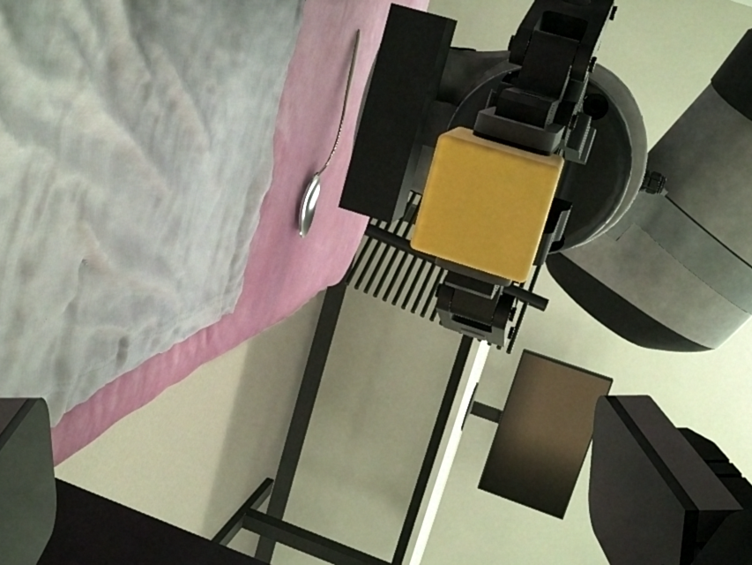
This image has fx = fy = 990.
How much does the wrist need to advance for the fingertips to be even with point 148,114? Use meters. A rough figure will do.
0.32 meters
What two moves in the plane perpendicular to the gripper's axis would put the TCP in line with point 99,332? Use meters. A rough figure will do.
0.11 meters to the left; 0.09 meters down
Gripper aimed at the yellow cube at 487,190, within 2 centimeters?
no
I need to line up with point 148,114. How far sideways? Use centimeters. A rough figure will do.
8 centimeters to the left
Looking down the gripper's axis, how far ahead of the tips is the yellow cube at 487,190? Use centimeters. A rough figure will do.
11 centimeters
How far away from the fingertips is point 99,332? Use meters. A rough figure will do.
0.34 meters
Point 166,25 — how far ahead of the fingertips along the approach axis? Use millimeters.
319 millimeters
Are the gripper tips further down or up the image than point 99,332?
down
